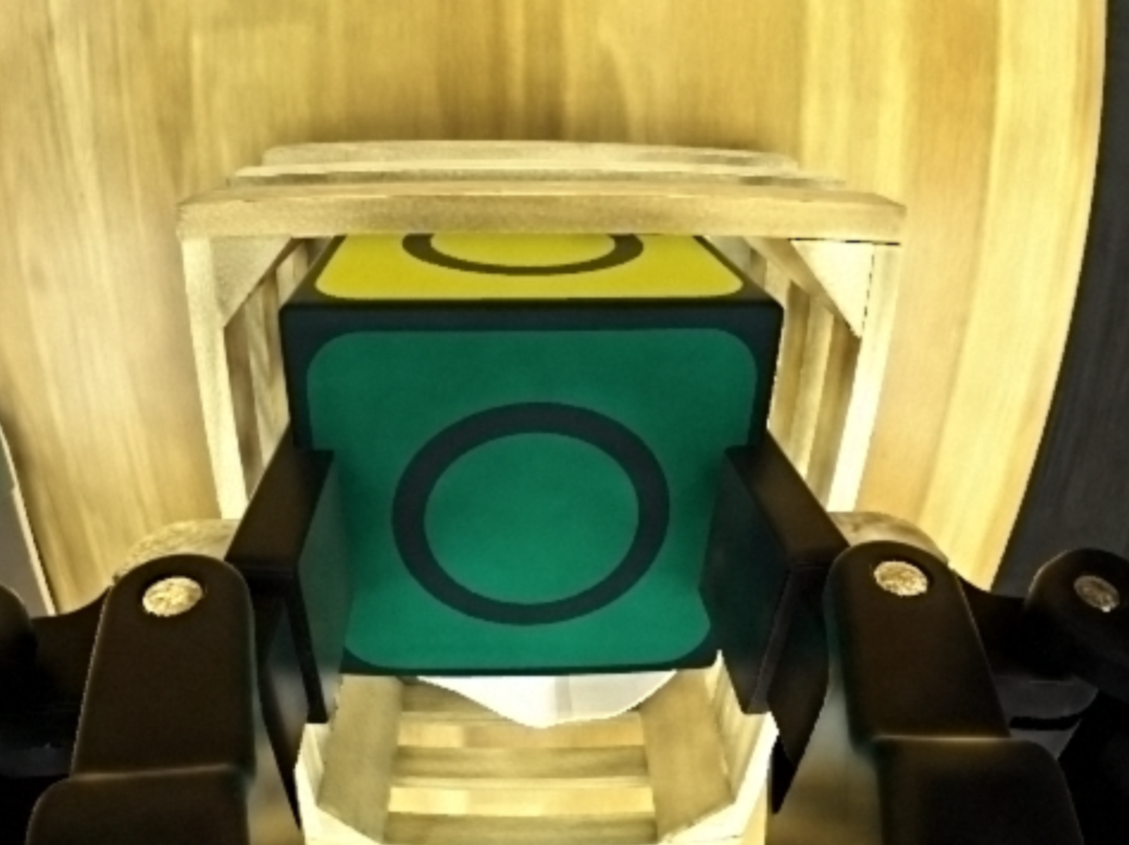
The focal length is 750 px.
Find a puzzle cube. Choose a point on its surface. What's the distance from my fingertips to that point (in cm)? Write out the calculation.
Where the fingertips would meet: at (524, 453), depth: about 10.0 cm
Puzzle cube: at (527, 486), depth: about 8.3 cm
Forward = object depth - fingertip depth = 8.3 - 10.0 = -1.7 cm
Right of the fingertips: about 0.0 cm
Down from the fingertips: about 0.2 cm
Distance = sqrt(forward^2 + right^2 + down^2) = sqrt((-1.7)^2 + 0.0^2 + 0.2^2) = 1.7 cm
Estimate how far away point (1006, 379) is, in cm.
17.4
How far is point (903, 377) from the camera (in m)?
0.174
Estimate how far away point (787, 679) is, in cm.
6.3
